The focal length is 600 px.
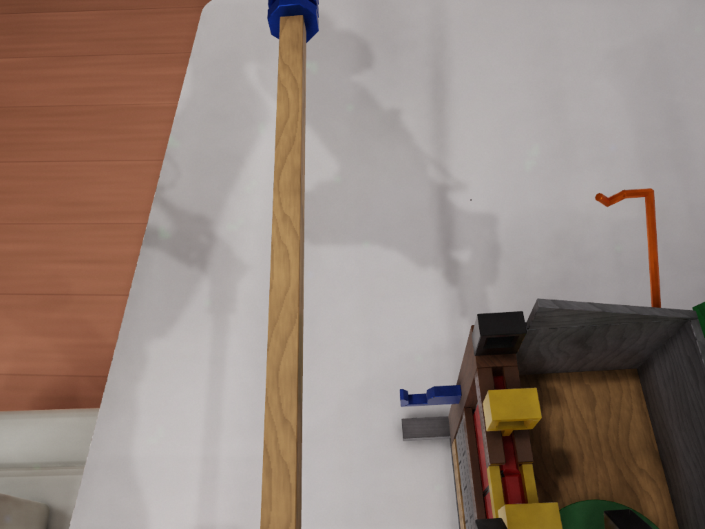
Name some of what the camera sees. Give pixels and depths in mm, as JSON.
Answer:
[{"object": "bar", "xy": [287, 269], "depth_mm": 182}]

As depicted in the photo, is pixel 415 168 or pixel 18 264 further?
pixel 18 264

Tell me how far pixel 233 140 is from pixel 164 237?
0.117 metres

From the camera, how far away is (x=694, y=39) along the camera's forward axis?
588 mm

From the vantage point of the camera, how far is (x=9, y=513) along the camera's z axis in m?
0.733

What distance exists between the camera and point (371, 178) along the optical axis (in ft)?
1.776

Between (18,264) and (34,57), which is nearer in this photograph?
(18,264)

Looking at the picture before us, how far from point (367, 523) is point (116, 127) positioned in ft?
4.720

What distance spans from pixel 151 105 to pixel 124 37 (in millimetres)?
291

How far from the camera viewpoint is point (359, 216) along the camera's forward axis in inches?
20.60

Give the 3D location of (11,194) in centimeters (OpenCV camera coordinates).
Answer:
(-85.2, -17.5, 151.0)

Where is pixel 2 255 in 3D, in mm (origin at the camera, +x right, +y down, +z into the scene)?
(-826, -20, 1426)

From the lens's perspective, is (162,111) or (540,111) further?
(162,111)

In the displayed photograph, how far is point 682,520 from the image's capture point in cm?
28.9

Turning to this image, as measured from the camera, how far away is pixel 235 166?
1.836 ft

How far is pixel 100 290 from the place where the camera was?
1361 mm

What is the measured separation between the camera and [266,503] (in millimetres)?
152

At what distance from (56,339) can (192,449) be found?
3.341 feet
